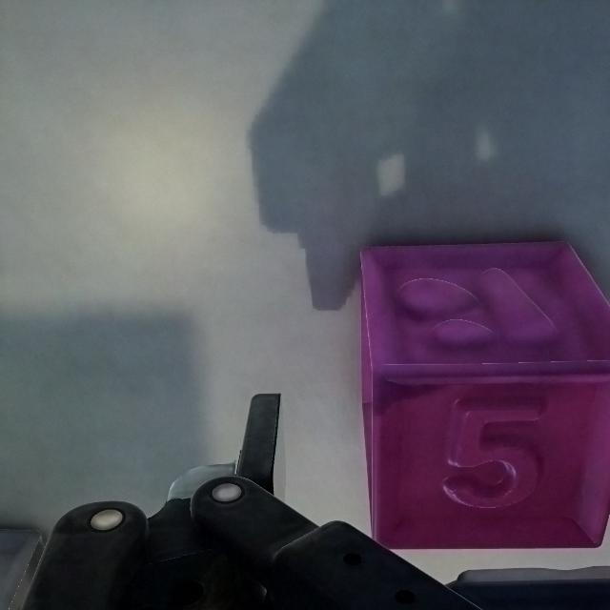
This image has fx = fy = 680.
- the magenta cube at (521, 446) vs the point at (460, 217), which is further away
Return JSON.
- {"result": "point at (460, 217)"}
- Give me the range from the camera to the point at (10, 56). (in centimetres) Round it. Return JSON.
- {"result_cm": 16}
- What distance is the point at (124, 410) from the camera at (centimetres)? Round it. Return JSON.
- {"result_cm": 21}
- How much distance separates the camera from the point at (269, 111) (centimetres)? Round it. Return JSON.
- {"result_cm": 16}
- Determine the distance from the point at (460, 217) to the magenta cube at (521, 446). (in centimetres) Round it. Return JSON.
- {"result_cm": 6}
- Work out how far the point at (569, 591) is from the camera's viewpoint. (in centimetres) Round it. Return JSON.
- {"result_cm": 9}
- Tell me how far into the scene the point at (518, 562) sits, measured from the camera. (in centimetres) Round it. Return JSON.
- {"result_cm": 24}
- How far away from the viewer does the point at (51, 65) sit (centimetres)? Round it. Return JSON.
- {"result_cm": 16}
